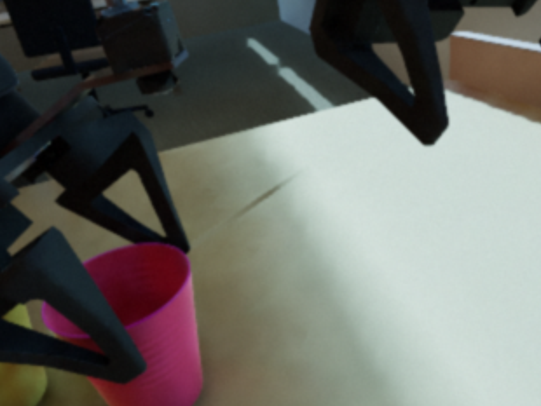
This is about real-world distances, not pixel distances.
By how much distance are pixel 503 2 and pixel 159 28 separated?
0.598 feet

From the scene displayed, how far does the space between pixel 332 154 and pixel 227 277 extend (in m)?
0.236

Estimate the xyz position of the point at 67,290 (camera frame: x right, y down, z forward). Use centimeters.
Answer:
(-7.2, 3.1, 18.2)

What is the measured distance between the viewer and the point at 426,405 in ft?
0.864

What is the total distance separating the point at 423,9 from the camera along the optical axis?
16.4cm

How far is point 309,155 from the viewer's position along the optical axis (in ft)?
1.890

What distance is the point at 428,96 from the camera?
0.164 meters

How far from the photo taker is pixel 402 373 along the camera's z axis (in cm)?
28.4

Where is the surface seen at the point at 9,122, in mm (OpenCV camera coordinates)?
(-106, -34, 210)

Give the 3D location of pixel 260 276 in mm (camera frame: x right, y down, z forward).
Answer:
(-5, 56, 389)

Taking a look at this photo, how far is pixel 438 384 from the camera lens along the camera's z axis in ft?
0.897

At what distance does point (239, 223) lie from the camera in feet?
1.527

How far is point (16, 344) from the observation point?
0.668ft

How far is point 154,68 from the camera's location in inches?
7.59
